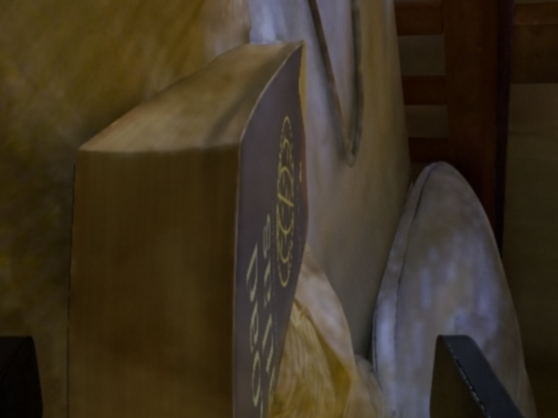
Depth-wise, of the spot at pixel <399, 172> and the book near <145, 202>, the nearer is the book near <145, 202>.
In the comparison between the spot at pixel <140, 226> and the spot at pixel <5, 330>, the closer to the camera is the spot at pixel <140, 226>.
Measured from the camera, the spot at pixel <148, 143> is 4 in away.
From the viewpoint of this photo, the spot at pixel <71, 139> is 5 in away.
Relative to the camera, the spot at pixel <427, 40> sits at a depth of 33 in.
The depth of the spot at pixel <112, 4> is 5 in.
